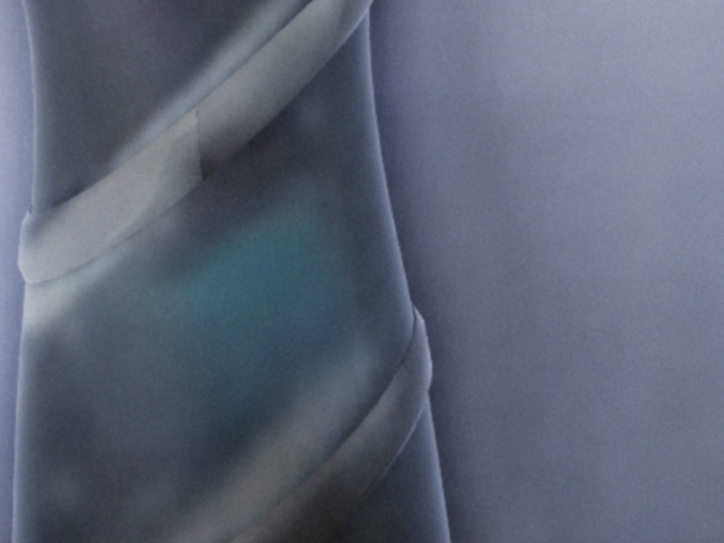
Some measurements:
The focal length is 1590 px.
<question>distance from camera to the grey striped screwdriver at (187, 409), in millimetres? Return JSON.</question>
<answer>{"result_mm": 78}</answer>
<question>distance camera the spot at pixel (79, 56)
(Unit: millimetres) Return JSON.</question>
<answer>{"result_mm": 78}</answer>
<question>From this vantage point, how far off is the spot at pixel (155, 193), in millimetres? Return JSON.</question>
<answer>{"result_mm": 77}</answer>
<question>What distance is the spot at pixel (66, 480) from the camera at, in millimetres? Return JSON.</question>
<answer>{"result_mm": 80}</answer>
